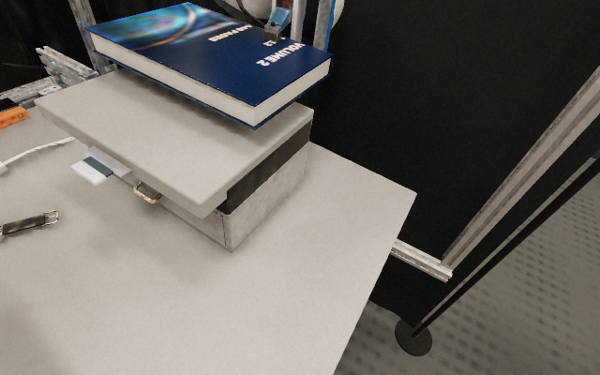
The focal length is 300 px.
**What is the true 3D distance from the blue book at (x=235, y=84) to the wristwatch at (x=23, y=225)? A rough figure will do.**
0.30 m

**How far is the small orange block at (x=13, y=113) away from point (x=106, y=294)? A rough figure will do.**
0.37 m

**Estimate the camera's range to the small orange block at (x=13, y=113). A rough figure will do.**
0.47 m

**How far from the camera would you say the wristwatch at (x=23, y=225) is? A rough figure will do.**
0.35 m

**Can you measure point (x=360, y=296) to point (x=478, y=84)? A rough figure will do.**
0.46 m

**which is deeper the blue book at (x=235, y=84) or point (x=408, y=348)**
Point (x=408, y=348)

